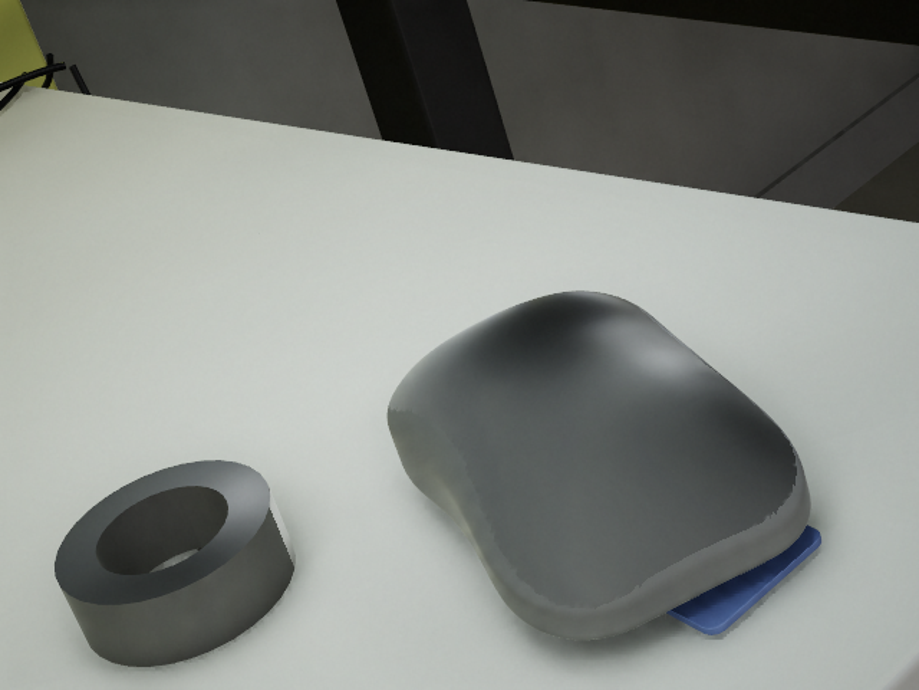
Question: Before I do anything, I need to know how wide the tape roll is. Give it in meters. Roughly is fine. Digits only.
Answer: 0.05

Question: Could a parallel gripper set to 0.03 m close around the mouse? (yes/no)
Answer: no

